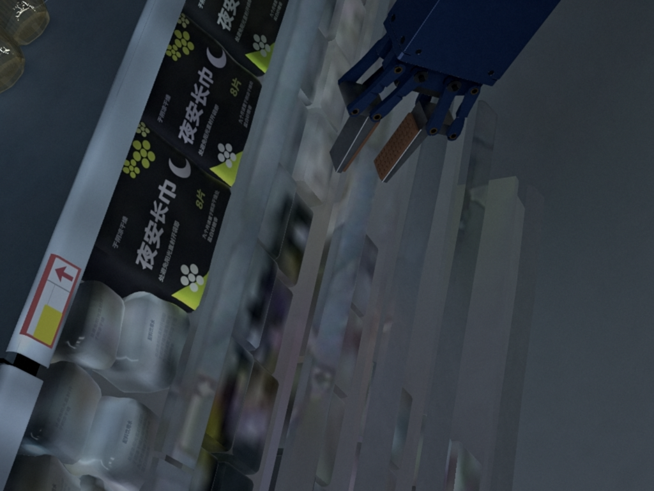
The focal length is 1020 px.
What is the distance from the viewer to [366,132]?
72.7 cm

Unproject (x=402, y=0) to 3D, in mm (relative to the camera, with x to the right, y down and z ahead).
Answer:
(50, -162, 674)

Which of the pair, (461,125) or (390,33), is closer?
(390,33)

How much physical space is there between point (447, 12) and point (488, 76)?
71 mm

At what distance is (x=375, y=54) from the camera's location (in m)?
0.703

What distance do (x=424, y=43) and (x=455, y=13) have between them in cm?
2.9

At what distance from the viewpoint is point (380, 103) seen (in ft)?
2.316

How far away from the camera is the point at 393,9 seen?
68.2 cm

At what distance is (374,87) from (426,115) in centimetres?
6.4

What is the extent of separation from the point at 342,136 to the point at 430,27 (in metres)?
0.126

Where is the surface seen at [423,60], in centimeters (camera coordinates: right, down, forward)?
(6.4, -12.2, 67.3)

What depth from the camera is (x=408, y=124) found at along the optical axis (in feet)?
2.460

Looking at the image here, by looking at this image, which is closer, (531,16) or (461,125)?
(531,16)

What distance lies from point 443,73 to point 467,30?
4.5cm

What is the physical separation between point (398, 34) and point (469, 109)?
0.289 feet

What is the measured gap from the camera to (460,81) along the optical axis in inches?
27.75

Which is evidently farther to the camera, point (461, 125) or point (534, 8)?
point (461, 125)

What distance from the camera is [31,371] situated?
1104 mm

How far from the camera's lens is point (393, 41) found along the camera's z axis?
2.217 feet

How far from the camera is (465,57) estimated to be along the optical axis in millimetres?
680

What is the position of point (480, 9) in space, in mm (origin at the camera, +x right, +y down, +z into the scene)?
(98, -150, 651)
